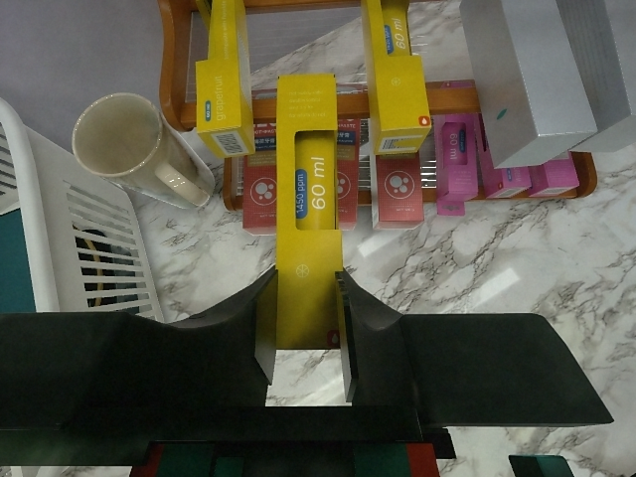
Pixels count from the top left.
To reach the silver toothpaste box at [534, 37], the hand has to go right.
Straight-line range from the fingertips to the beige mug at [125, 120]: 30cm.
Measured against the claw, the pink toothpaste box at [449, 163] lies right.
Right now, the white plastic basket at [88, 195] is 36cm from the gripper tips.
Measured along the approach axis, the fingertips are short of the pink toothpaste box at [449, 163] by 20cm.
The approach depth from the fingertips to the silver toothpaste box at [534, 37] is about 14cm.
